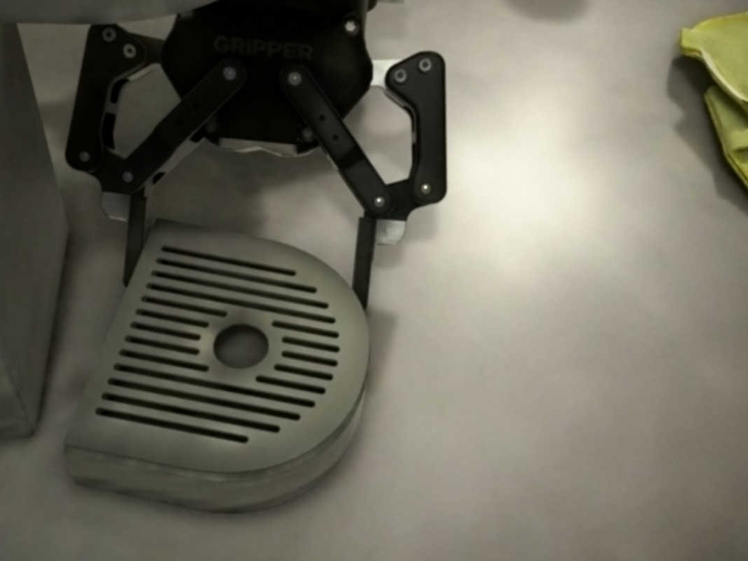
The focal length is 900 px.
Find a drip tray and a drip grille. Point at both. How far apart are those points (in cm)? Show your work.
Drip tray: at (123, 476), depth: about 31.8 cm
Drip grille: at (325, 416), depth: about 32.2 cm
Difference in the image plane: about 7.4 cm
Depth difference = 32.2 - 31.8 = 0.4 cm
Total distance = sqrt(difference in the image plane^2 + depth difference^2) = sqrt(7.4^2 + 0.4^2) = 7.4 cm
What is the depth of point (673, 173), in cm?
44.7
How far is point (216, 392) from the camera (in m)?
0.326
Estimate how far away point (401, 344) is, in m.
0.379
